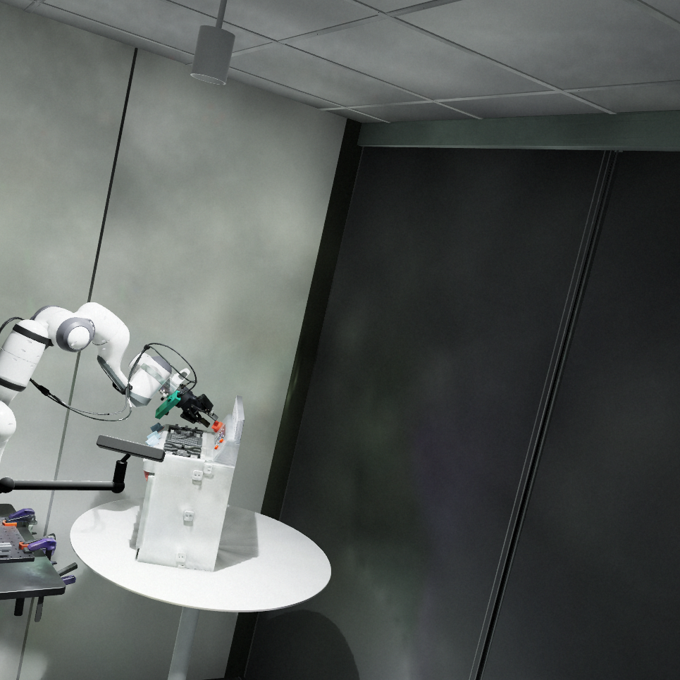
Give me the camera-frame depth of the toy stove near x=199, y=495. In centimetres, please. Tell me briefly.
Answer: The toy stove near x=199, y=495 sits about 251 cm away.
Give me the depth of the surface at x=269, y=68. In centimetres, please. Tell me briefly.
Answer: The surface at x=269, y=68 sits about 284 cm away.
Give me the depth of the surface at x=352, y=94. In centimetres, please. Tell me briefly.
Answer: The surface at x=352, y=94 sits about 297 cm away.
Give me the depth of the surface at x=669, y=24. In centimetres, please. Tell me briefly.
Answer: The surface at x=669, y=24 sits about 154 cm away.
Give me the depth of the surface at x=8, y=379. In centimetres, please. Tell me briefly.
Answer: The surface at x=8, y=379 sits about 223 cm away.
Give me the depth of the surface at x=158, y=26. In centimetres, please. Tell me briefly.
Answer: The surface at x=158, y=26 sits about 258 cm away.
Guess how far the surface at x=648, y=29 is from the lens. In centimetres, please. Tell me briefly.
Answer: Its depth is about 160 cm.
